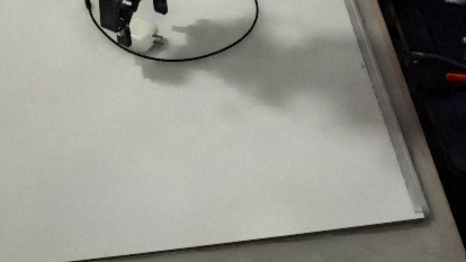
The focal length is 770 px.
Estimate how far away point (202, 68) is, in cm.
115.6
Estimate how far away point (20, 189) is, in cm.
97.9
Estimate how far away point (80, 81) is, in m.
1.127
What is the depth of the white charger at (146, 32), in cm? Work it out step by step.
Real size ≈ 4.6 cm
Opposite edges: (146, 21), (146, 50)
Apparent size = 50 - 21 = 29 px
Distance from the camera = focal length * real size / apparent size = 770 * 4.6 / 29 = 122.1 cm
